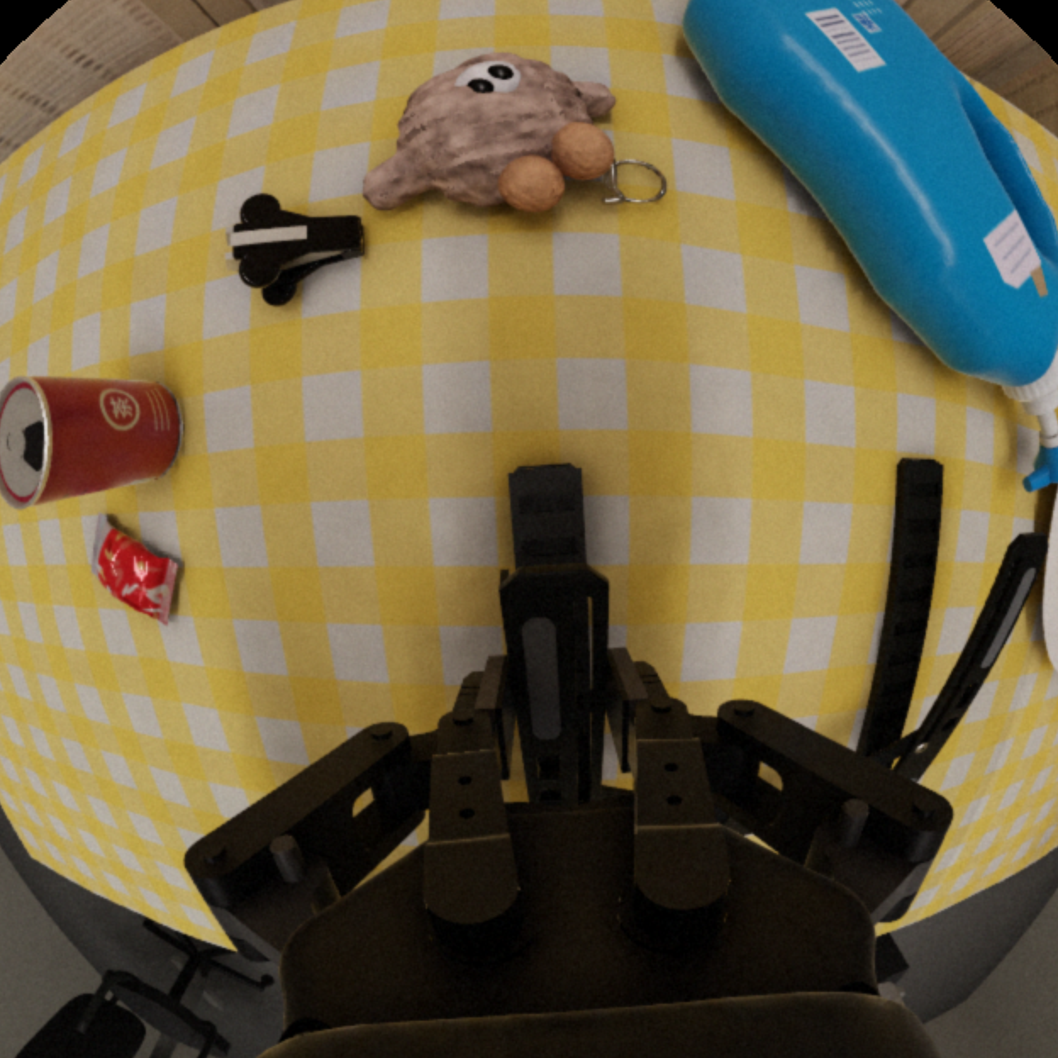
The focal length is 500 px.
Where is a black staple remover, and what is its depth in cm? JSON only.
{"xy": [306, 243], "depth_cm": 15.4}
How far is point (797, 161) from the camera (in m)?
0.14
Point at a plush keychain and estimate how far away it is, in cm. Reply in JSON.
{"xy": [538, 119], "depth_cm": 12.4}
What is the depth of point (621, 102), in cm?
15.5
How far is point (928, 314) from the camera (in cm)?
14.1
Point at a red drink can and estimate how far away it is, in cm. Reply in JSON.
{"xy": [102, 448], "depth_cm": 14.2}
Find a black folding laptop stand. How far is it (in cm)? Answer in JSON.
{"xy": [558, 750], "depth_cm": 16.3}
